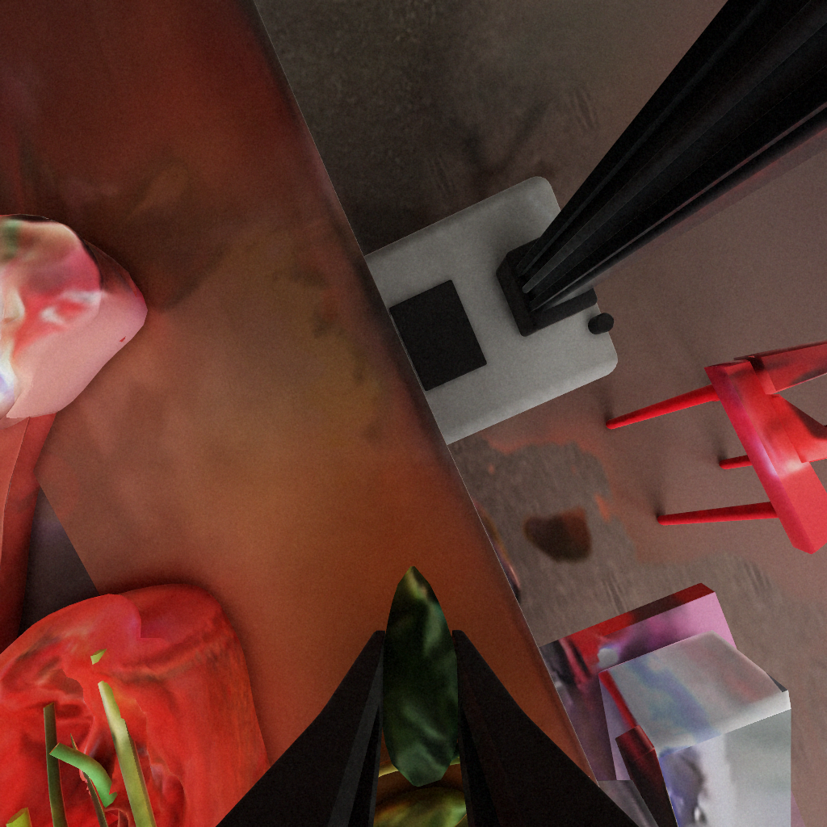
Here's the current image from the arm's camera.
how to center the jaws on the leftover stem at [136, 789]? left or right, up or down, how much
(1) right 10.4 cm and down 7.1 cm
(2) left 10.4 cm and down 7.1 cm
(3) left 10.4 cm and up 7.1 cm
(4) right 10.4 cm and up 7.1 cm
Answer: 2
I need the distance between the fingertips and the thin stem at [52, 737].
(1) 30.0 cm
(2) 16.3 cm
Answer: 2
How much more must the gripper move forward for its fingers to be level with the leftover stem at [136, 789]?
Answer: 1.7 cm
